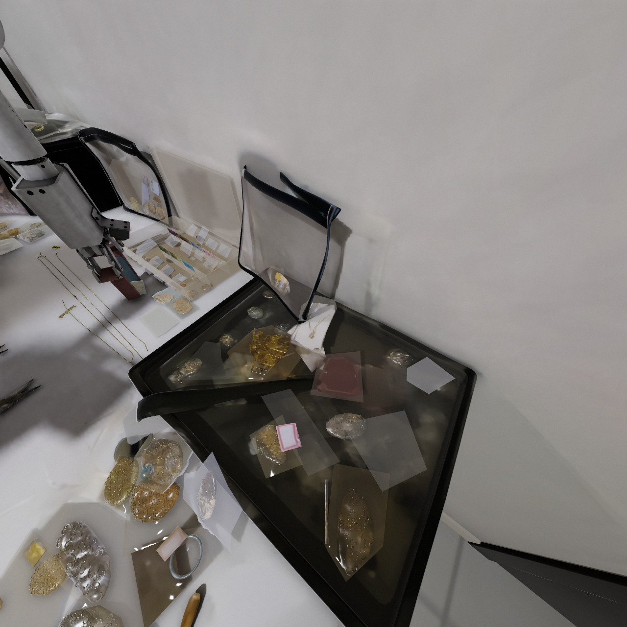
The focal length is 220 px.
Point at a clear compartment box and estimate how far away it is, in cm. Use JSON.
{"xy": [178, 242], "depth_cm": 51.7}
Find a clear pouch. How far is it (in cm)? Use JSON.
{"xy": [270, 248], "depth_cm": 34.0}
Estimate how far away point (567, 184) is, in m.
0.166
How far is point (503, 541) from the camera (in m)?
0.620
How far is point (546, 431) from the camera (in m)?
0.312
